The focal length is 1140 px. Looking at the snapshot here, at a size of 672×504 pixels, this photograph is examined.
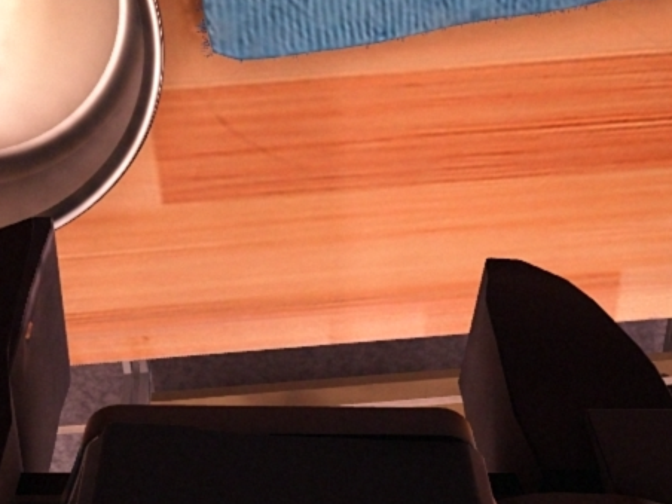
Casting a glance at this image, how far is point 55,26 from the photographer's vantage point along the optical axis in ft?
0.810

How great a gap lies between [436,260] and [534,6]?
0.073 meters

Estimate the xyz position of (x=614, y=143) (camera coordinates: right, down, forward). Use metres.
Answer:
(0.067, -0.026, 0.281)

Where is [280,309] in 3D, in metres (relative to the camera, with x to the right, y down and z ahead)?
(-0.015, 0.015, 0.299)

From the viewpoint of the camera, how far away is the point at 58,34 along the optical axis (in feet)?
0.814

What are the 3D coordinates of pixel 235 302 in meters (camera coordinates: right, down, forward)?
(-0.026, 0.013, 0.296)

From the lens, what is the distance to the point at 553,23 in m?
0.261

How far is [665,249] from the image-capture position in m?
0.300

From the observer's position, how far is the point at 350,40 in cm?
25.1

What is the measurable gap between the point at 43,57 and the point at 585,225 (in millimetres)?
140

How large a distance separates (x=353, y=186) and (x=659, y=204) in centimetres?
7.8

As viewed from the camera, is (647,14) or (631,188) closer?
(647,14)

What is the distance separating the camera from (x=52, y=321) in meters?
0.143

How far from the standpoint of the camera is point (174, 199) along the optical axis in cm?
27.7

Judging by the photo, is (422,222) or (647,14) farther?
(422,222)

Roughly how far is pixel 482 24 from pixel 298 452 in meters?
0.196

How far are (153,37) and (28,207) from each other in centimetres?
5.3

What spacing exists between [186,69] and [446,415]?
0.189 meters

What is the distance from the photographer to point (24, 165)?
26.4cm

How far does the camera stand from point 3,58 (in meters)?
0.250
